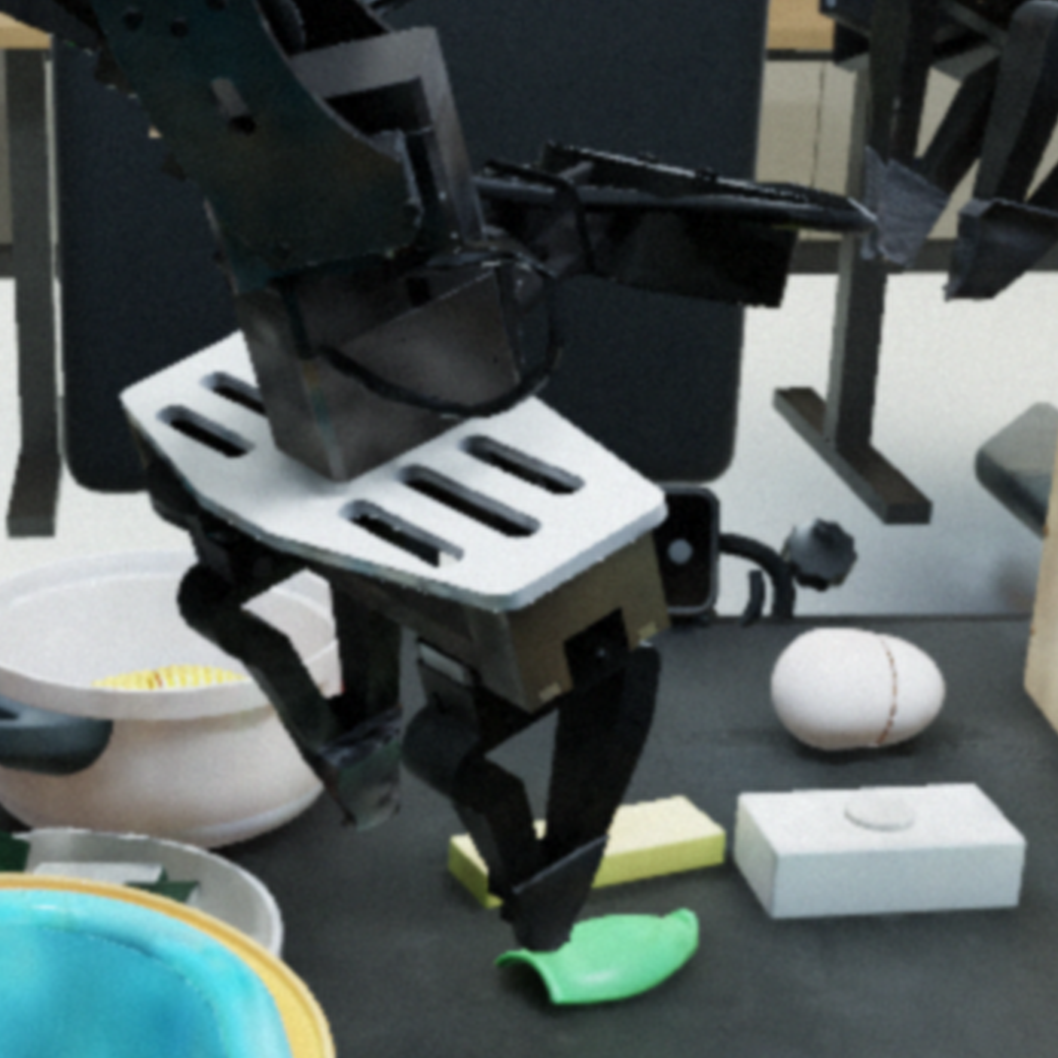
Width across the toy boiled egg near (824,705), please.

roughly 0.038 metres

So how far away from us is the toy boiled egg near (824,705) in this picture?

roughly 0.679 metres

